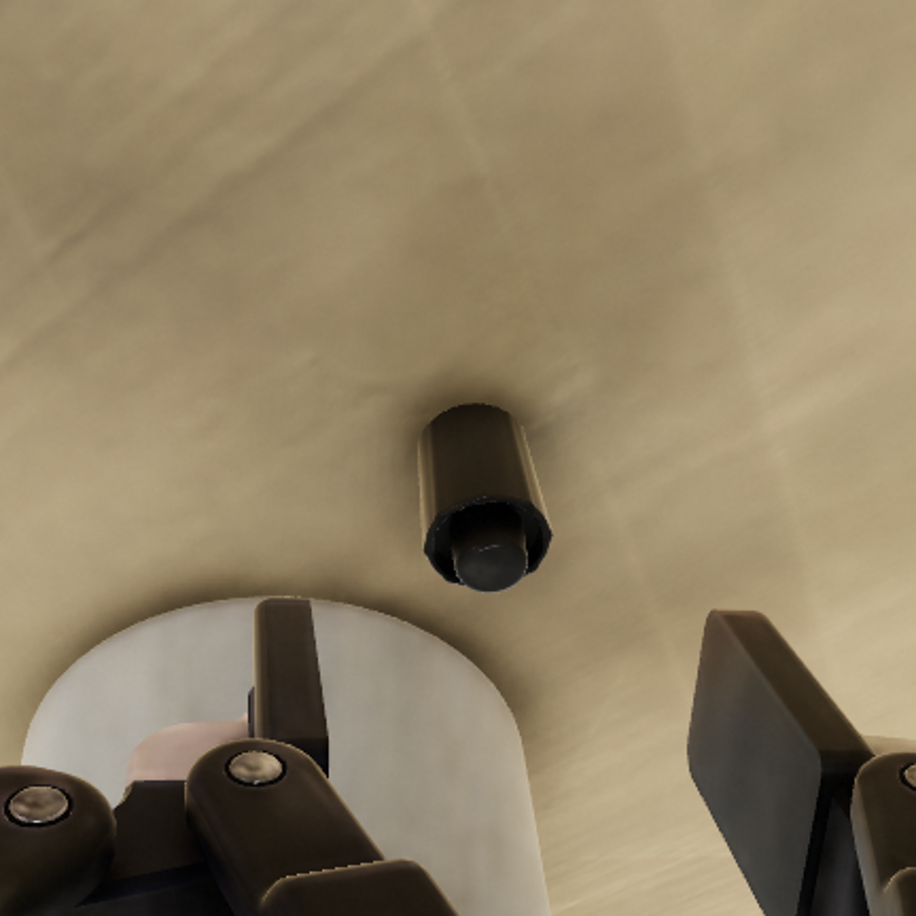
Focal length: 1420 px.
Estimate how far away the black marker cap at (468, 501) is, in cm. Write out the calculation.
Actual span ~ 1.7 cm
Edge pixels: (422, 515), (538, 481)
Span in the image = sqrt((538 - 422)**2 + (515 - 481)**2) = 121 px
Distance = focal length * actual span / span in the image = 1420 * 1.7 / 121 = 20.0 cm
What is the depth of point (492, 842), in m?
0.212
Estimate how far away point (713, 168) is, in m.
0.188
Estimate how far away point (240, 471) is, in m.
0.220
